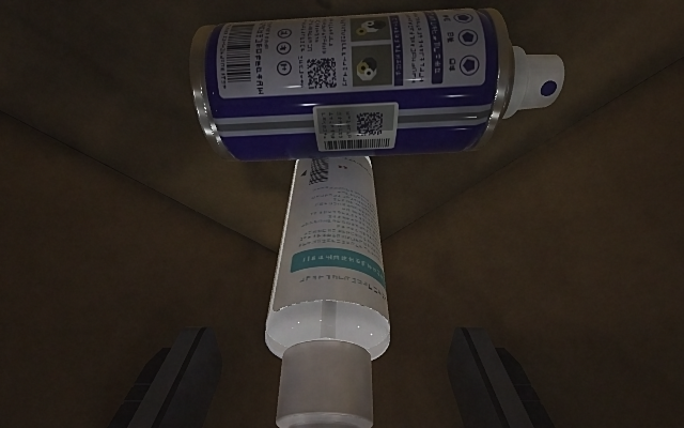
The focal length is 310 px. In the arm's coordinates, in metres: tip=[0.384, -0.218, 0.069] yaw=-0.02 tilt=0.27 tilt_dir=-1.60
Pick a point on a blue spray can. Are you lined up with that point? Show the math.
Blue spray can: at (446, 81)
Spot straight below the gripper: (335, 291)
Error right in the image ≈ 0.032 m
Error up in the image ≈ 0.061 m
Image right, in the arm's axes = (cos(yaw), sin(yaw)) = (cos(-0.02), sin(-0.02)) = (1.000, -0.020)
Image up, in the arm's axes = (-sin(yaw), cos(yaw)) = (0.020, 1.000)
Move = error right · image right + error up · image up = 0.032 · (1.000, -0.020) + 0.061 · (0.020, 1.000) = (0.033, 0.060) m
Target = tip + move = (0.384, -0.218) + (0.033, 0.060) = (0.417, -0.158) m
Length of the move = √(0.033² + 0.060²) = 0.068 m
Lined up (within 0.02 m)? 0.068 ≥ 0.02, so no
